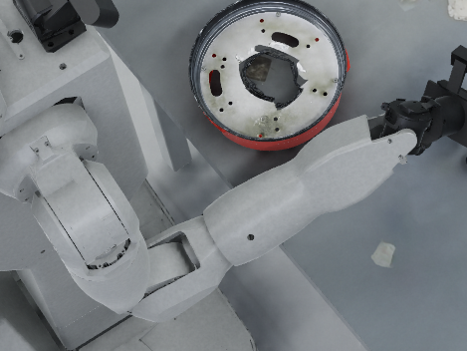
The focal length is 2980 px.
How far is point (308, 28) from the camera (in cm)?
454.4
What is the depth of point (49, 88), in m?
3.928
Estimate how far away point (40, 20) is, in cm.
389.5
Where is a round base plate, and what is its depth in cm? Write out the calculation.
Pixel: (251, 109)
Opposite edges: (214, 15), (325, 126)
Apparent size = √((325 − 214)² + (126 − 15)²) = 157 px
Physical size ≈ 24.2 cm
Depth = focal length × physical size / apparent size = 2980 × 24.2 / 157 = 459.3 cm
